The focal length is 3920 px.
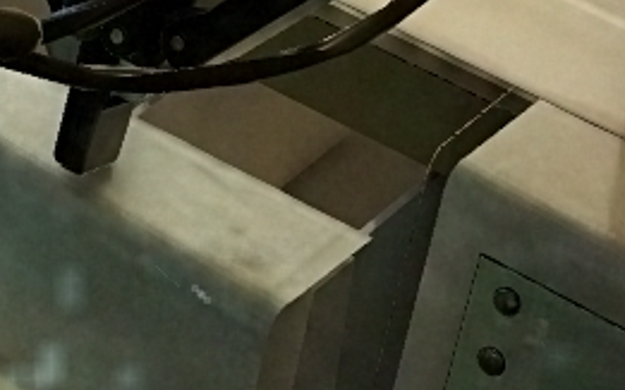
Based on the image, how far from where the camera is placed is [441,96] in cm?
114.7

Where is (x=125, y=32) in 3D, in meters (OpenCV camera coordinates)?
(-0.050, -0.043, 1.042)

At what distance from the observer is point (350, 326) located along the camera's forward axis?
3.805 feet

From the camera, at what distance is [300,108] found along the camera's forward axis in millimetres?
1270

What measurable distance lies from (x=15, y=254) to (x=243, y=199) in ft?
0.219

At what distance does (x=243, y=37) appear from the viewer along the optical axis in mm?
1024

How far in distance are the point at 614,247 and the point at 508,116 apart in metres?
0.072

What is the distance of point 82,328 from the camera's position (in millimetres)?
1082

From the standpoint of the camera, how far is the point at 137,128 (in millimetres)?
1095

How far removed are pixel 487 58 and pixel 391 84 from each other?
3.2 centimetres

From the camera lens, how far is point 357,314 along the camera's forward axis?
1160 mm

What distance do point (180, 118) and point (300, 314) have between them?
5.95 inches

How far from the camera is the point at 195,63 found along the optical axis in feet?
3.390

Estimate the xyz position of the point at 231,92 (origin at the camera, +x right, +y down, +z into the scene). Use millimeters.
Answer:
(-25, -32, 1221)

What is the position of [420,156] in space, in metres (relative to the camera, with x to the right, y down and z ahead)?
(0.032, -0.011, 1.163)

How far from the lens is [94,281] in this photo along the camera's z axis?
1074mm
